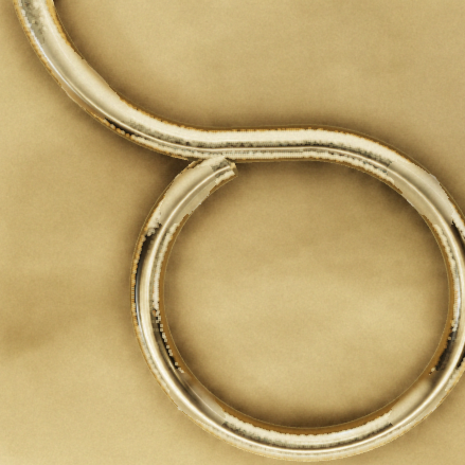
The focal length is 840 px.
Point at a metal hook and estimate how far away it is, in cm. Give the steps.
Location: (53, 48)
Edge pixels: (155, 380), (264, 125)
Size in pixels = sqrt((264 - 155)^2 + (380 - 125)^2) = 277 px
Physical size ≈ 2.8 cm
Depth = focal length * physical size / size in pixels = 840 * 2.8 / 277 = 8.5 cm
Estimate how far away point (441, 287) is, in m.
0.087
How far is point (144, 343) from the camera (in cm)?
8.5
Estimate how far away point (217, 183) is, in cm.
8.1
